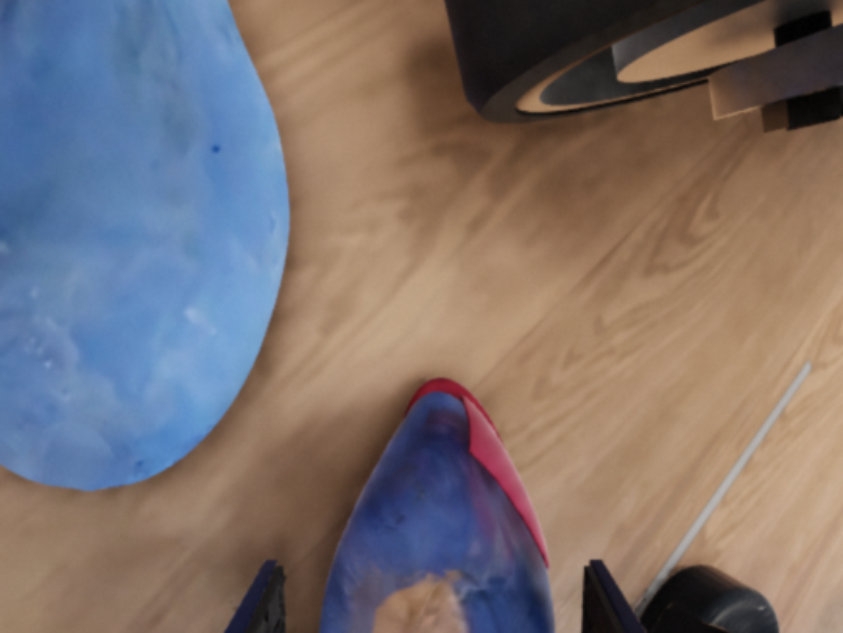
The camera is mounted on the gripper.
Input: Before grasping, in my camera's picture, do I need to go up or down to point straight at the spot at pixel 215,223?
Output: up
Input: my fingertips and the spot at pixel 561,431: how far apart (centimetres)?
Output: 11.4
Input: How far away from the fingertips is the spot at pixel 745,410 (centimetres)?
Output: 24.9
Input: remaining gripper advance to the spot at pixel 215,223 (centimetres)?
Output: 1.7
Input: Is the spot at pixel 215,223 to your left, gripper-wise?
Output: Yes.
